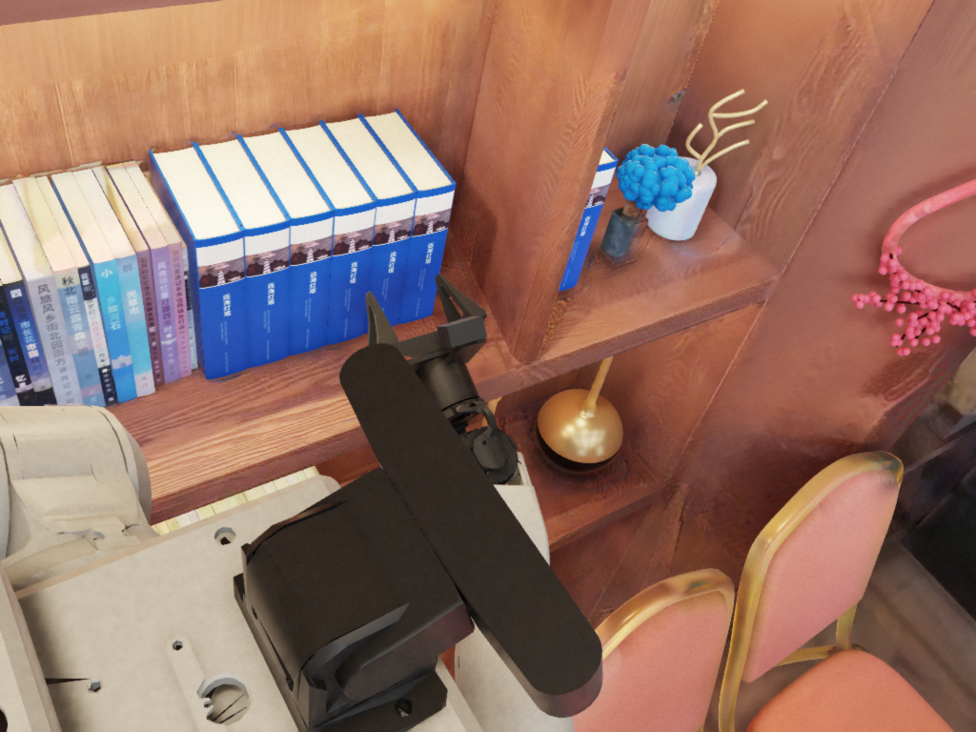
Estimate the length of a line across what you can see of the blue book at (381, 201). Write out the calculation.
Actual size ≈ 20.8 cm
Endpoints: (358, 114), (403, 284)
Apparent size = √((403 − 358)² + (284 − 114)²) = 176 px
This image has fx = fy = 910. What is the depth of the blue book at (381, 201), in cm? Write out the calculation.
Distance = focal length × actual size ÷ apparent size = 910 × 20.8 ÷ 176 = 107.5 cm
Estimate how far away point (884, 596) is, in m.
2.481
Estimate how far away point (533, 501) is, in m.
0.934
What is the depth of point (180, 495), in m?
0.960
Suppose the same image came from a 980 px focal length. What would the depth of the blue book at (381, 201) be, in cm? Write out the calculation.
Distance = focal length × actual size ÷ apparent size = 980 × 20.8 ÷ 176 = 115.8 cm
